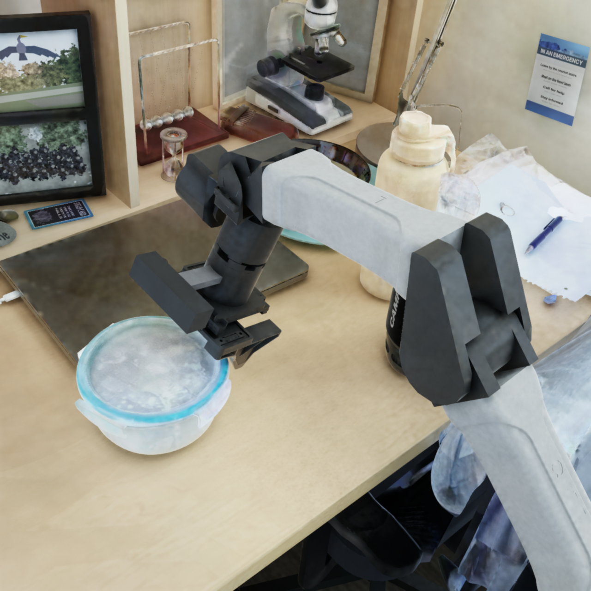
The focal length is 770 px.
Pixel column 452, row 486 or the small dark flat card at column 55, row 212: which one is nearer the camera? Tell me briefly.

Looks like pixel column 452, row 486.

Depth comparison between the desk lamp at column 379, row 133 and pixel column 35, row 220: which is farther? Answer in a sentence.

The desk lamp at column 379, row 133 is deeper.

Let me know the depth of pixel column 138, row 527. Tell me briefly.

Estimated at 77.2 centimeters.

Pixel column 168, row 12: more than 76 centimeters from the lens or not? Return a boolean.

true

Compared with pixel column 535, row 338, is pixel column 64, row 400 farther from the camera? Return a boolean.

false

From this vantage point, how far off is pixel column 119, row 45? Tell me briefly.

101.7 centimeters, roughly.

